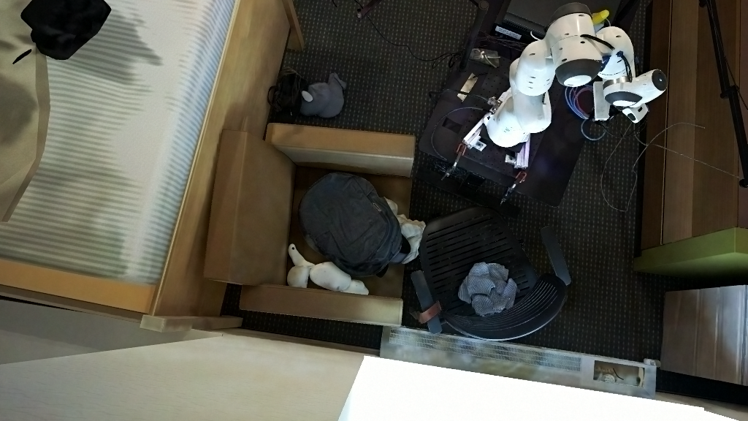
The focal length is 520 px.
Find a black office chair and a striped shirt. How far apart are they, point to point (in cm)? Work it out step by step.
Black office chair: at (433, 281), depth ≈ 225.5 cm
Striped shirt: at (481, 281), depth ≈ 217.8 cm
Gap in the image plane ≈ 19.2 cm
Depth gap = 225.5 - 217.8 = 7.7 cm
Total distance = √(gap in the image plane² + depth gap²) = √(19.2² + 7.7²) = 20.7 cm
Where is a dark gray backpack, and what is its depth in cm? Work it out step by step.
Pixel: (343, 213)
Opposite edges: (311, 185), (388, 263)
Size in pixels = √((388 - 311)² + (263 - 185)²) = 110 px
Physical size ≈ 46.8 cm
Distance from the camera = focal length · physical size / size in pixels = 520 · 46.8 / 110 = 221.2 cm
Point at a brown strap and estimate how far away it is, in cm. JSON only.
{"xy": [428, 312], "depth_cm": 199.4}
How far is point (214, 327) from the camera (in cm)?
221.0
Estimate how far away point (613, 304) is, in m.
2.66
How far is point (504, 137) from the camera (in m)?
1.96
